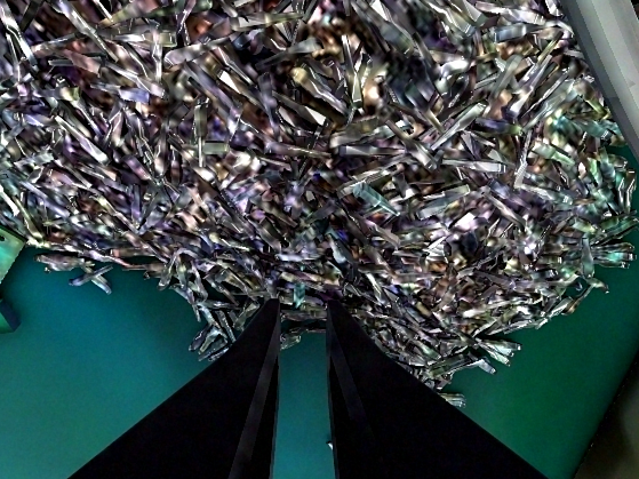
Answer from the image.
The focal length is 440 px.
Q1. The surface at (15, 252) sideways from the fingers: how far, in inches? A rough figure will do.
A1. 3 in to the left

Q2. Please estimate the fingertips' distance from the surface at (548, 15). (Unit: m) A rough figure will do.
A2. approximately 0.09 m

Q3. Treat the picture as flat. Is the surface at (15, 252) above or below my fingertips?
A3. above

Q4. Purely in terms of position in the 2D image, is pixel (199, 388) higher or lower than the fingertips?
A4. lower

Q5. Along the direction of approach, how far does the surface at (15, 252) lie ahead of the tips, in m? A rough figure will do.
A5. approximately 0.01 m

